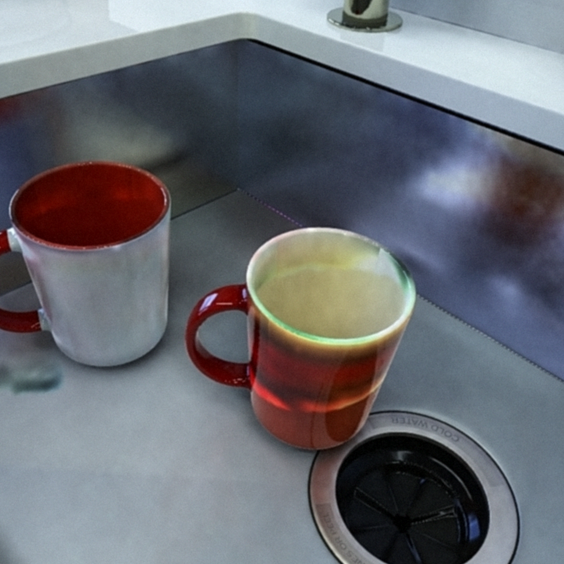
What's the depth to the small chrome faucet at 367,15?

409 mm

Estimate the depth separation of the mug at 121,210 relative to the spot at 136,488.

64 mm

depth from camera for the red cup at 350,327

361 mm

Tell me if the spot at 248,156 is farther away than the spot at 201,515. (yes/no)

yes

